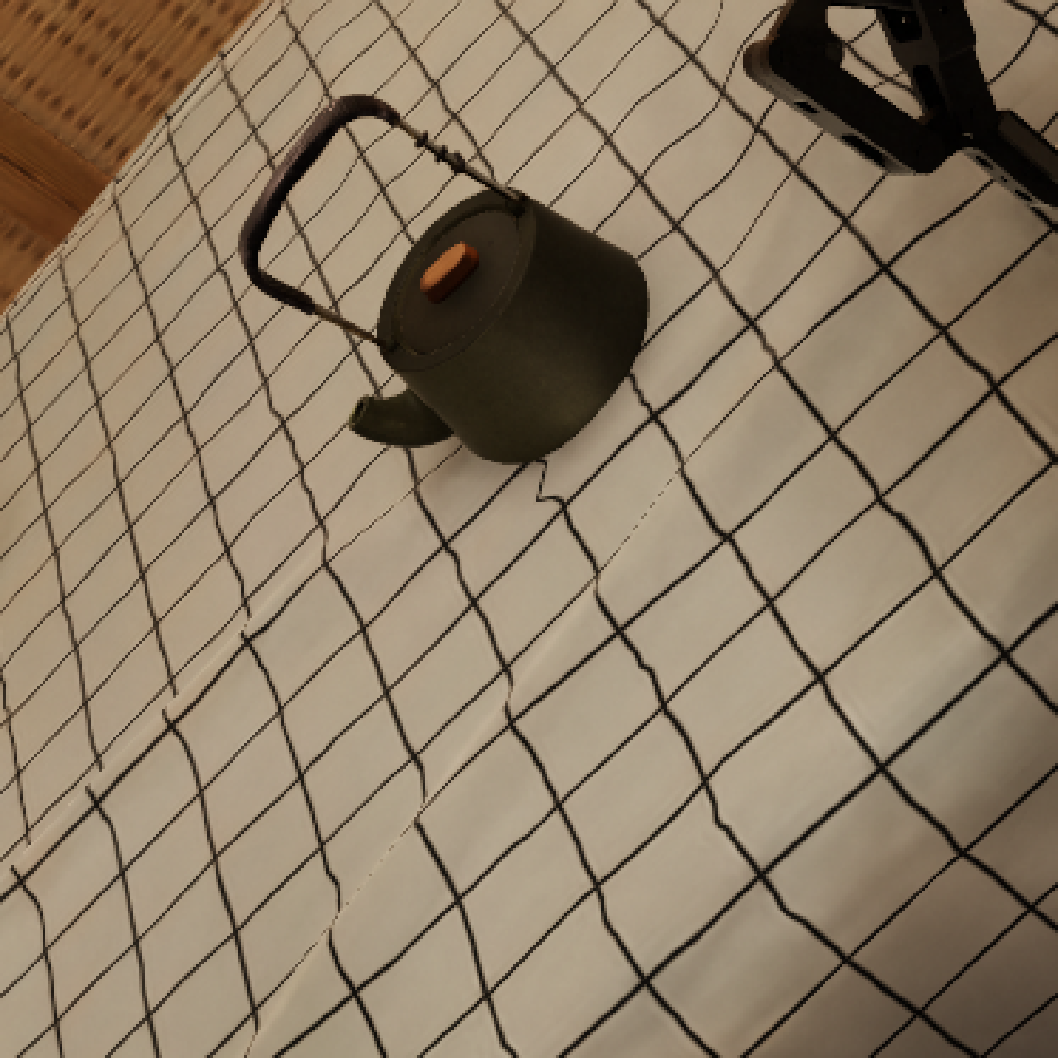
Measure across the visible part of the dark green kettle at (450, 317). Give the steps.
Physical size ≈ 13.8 cm
Edges: (258, 198), (600, 410)
Size in pixels = sqrt((600 - 258)^2 + (410 - 198)^2) = 402 px
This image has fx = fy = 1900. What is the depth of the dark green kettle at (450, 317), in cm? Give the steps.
Depth = focal length * physical size / size in pixels = 1900 * 13.8 / 402 = 65.2 cm
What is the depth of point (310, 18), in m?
0.997
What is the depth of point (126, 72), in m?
1.315
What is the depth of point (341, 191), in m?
0.893
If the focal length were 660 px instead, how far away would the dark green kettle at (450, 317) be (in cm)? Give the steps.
Depth = focal length * physical size / size in pixels = 660 * 13.8 / 402 = 22.7 cm
